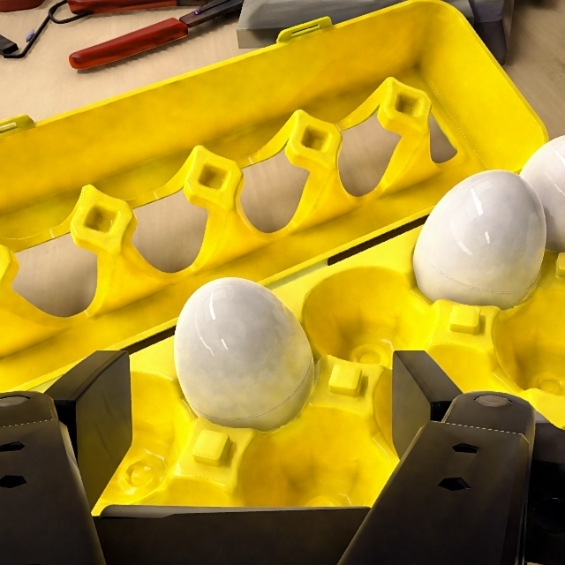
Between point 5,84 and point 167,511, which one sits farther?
point 5,84

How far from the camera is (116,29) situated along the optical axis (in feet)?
1.570

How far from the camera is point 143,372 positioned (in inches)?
8.58

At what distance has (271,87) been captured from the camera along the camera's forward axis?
297 millimetres

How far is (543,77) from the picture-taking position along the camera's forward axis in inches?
15.09

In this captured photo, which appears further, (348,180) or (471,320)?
(348,180)

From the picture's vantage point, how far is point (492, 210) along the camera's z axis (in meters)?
0.213

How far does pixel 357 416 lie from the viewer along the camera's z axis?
7.72 inches

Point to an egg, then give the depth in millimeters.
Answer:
(455, 262), 220 millimeters

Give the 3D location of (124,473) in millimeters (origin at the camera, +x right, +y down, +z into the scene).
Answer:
(-55, 67, 221)

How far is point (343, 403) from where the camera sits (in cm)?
19.9

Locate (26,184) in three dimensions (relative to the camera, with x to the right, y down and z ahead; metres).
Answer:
(-0.110, -0.042, 0.271)

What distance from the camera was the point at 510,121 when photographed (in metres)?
0.295

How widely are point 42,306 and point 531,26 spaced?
363 millimetres

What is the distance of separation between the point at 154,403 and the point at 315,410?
0.060 meters

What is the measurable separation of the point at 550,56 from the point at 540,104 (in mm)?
58

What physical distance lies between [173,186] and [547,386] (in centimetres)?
17.3

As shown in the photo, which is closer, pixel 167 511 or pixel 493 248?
pixel 167 511
